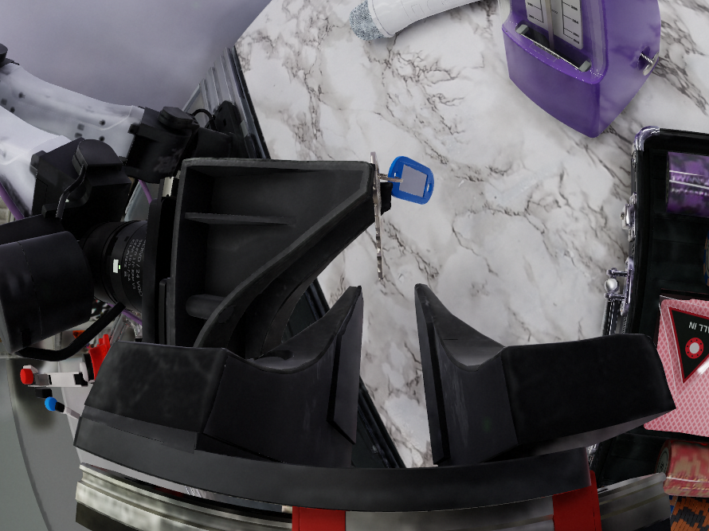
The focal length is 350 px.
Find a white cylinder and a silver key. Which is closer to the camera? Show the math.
White cylinder: at (403, 5), depth ~ 26.7 cm
Silver key: at (378, 235), depth ~ 13.9 cm
Compare the depths: 13.9 < 26.7
Closer: silver key
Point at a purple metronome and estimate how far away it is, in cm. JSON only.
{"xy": [621, 74], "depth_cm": 16.9}
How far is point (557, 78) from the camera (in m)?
0.184
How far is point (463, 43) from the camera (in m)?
0.277
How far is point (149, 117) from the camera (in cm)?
29.8
